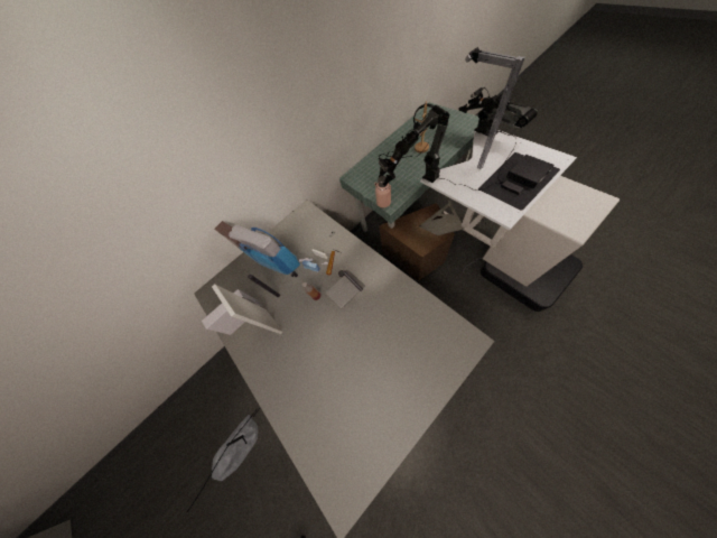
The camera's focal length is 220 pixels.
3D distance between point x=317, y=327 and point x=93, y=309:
1.19m
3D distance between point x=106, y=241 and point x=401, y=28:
2.11m
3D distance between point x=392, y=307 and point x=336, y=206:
1.19m
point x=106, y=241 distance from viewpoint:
1.04m
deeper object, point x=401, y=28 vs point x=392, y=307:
Point x=401, y=28
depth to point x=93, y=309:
1.17m
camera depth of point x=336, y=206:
2.02m
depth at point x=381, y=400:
1.04m
